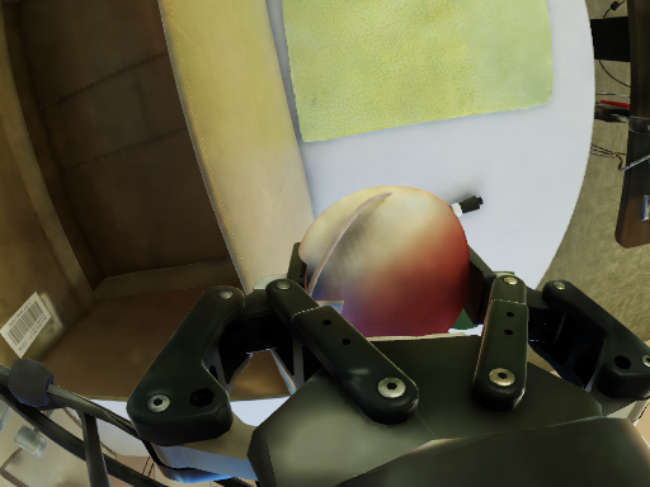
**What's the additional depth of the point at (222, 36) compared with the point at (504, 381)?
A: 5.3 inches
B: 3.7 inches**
A

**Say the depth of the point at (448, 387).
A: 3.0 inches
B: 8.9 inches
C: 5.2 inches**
A

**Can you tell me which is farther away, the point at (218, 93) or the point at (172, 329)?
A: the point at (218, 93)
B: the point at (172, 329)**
B

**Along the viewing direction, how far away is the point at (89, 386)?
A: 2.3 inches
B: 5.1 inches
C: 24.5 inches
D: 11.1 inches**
D

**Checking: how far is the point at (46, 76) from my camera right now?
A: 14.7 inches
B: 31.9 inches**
A

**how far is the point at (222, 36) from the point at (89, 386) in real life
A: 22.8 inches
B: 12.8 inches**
B

